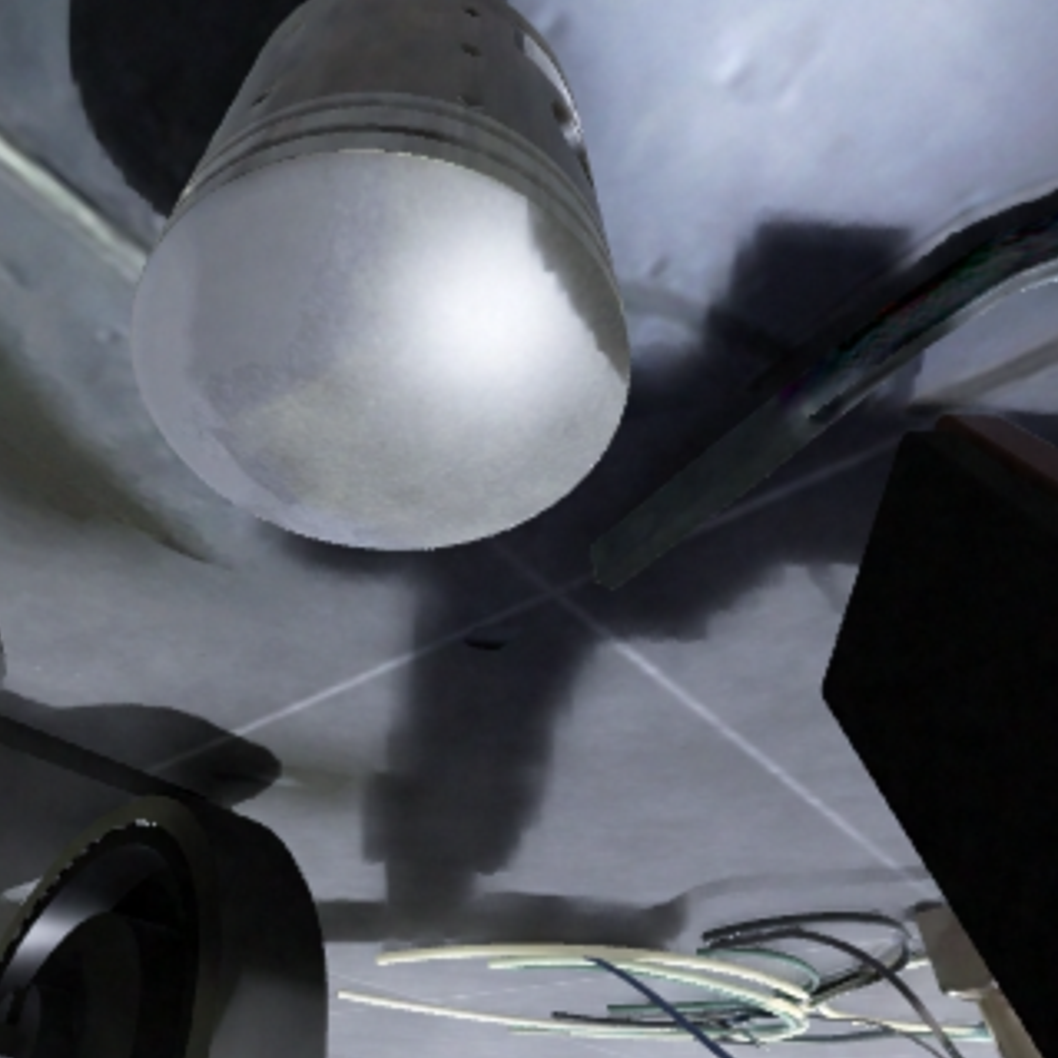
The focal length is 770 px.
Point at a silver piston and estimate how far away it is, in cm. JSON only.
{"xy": [376, 316], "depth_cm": 7.6}
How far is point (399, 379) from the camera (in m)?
0.08
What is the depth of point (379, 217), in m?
0.07
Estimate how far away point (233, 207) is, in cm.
7.3
